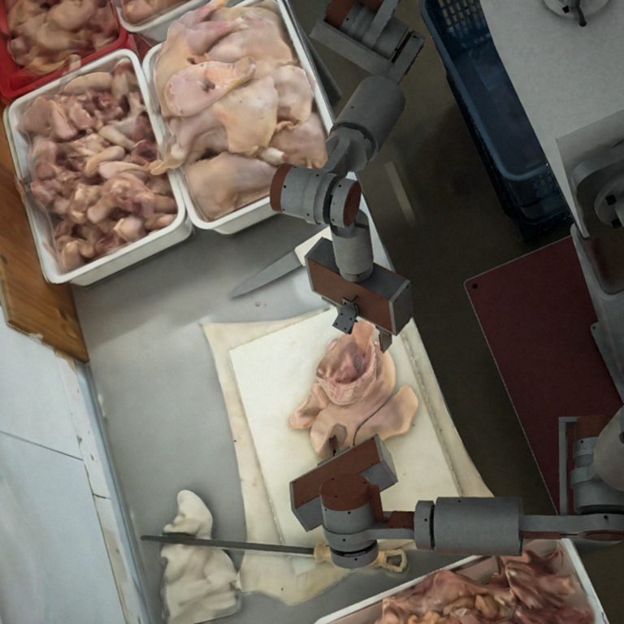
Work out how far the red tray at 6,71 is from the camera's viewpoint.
Seen from the camera, the red tray at 6,71 lies at a depth of 7.1 feet.
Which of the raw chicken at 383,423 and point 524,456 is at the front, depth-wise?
Measured from the camera, the closer of the raw chicken at 383,423 and point 524,456 is the raw chicken at 383,423.
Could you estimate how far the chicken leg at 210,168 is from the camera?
The chicken leg at 210,168 lies at roughly 6.2 feet from the camera.
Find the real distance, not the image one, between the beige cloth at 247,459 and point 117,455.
Point 117,455 lies at a distance from the beige cloth at 247,459 of about 0.8 feet.
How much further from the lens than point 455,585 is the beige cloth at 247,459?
The distance from the camera to the beige cloth at 247,459 exceeds that to point 455,585 by 1.1 feet.
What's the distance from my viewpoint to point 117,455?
Measured from the camera, point 117,455 is 6.4 feet away.
